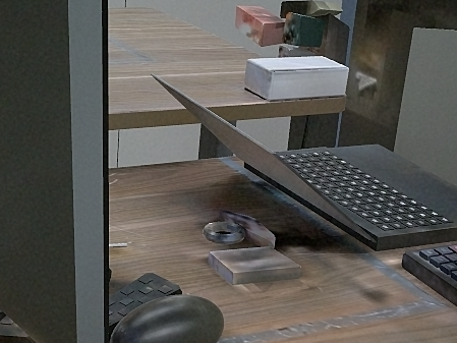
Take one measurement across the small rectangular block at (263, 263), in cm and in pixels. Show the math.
Actual size ≈ 8.6 cm
Endpoints: (213, 268), (294, 261)
Size in pixels = √((294 - 213)² + (268 - 261)²) = 81 px
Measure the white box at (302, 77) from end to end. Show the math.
Actual size ≈ 15.6 cm
Endpoints: (244, 80), (347, 76)
Size in pixels = √((347 - 244)² + (80 - 76)²) = 103 px
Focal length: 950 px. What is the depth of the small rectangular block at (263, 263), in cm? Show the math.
Depth = focal length · actual size / size in pixels = 950 · 8.6 / 81 = 100.9 cm
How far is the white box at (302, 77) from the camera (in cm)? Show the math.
Depth = focal length · actual size / size in pixels = 950 · 15.6 / 103 = 143.9 cm
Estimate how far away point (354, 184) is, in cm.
122.6
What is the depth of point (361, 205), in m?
1.161
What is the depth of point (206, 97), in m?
1.380
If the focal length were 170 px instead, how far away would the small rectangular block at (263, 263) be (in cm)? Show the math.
Depth = focal length · actual size / size in pixels = 170 · 8.6 / 81 = 18.0 cm
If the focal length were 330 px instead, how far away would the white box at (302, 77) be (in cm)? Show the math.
Depth = focal length · actual size / size in pixels = 330 · 15.6 / 103 = 50.0 cm
